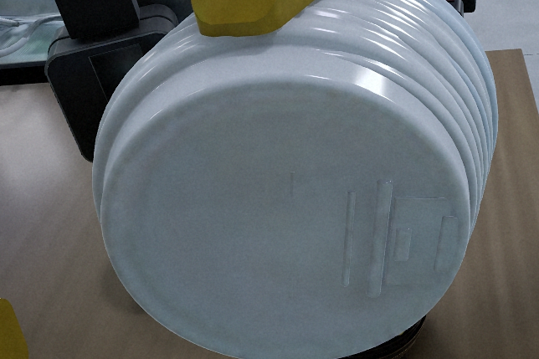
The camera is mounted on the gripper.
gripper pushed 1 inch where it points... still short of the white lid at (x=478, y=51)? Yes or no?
Yes.

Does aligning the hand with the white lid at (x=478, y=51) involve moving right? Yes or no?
Yes.

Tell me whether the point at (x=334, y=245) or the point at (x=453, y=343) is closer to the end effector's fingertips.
The point at (x=334, y=245).

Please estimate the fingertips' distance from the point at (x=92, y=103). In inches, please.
5.6 inches.

